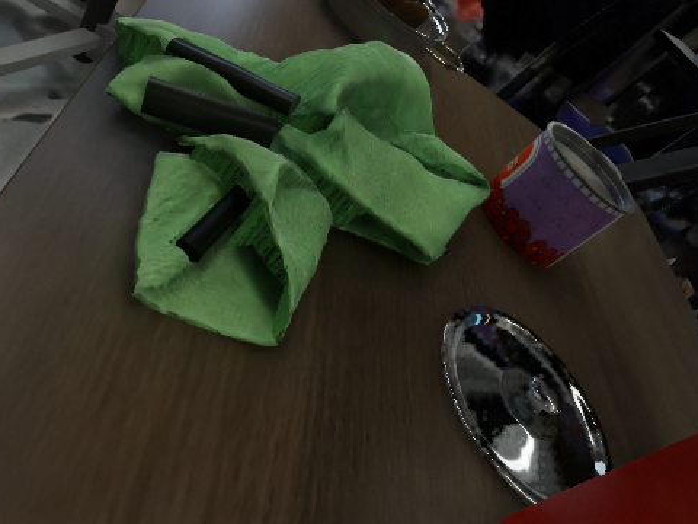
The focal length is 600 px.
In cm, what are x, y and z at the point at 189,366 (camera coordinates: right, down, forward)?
(-4.5, 3.0, 17.0)

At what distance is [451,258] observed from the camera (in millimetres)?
303

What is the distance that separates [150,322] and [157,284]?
0.036 ft

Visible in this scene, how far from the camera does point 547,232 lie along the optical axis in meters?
0.339

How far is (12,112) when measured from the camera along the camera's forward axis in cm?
111.1

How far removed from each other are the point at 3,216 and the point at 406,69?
19.1 cm

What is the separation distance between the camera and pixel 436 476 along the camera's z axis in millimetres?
206

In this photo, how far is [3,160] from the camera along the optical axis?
1036mm

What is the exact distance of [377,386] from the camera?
0.702ft

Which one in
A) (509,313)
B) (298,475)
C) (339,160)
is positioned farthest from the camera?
(509,313)

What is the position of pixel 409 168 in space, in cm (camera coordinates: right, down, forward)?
(2.6, -4.1, 26.6)

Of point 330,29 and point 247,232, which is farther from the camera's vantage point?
point 330,29

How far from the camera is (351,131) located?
241 millimetres

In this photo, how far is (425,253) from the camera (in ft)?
0.861

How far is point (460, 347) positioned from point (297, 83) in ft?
0.420

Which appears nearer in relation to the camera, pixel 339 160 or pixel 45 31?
pixel 339 160
